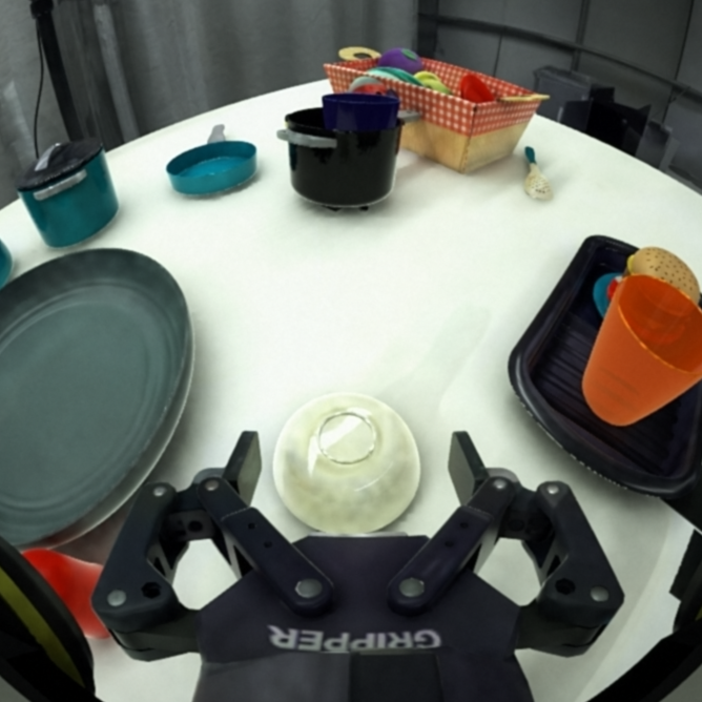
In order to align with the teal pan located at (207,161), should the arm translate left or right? The answer is left.
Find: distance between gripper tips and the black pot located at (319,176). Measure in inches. The black pot located at (319,176) is 9.8in away.
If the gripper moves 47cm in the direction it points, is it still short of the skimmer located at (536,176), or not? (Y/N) N
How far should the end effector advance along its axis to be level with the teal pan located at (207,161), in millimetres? Estimated 359mm.
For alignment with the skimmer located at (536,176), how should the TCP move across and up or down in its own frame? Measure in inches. It's 9.2in right and 6.3in up.
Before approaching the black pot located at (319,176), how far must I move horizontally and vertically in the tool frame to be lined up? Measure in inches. You'd move 1.1in left and 5.4in up.
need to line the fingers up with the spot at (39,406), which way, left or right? Should be left.
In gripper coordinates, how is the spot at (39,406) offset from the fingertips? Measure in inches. You'd move 8.8in left, 0.6in down and 1.3in forward.
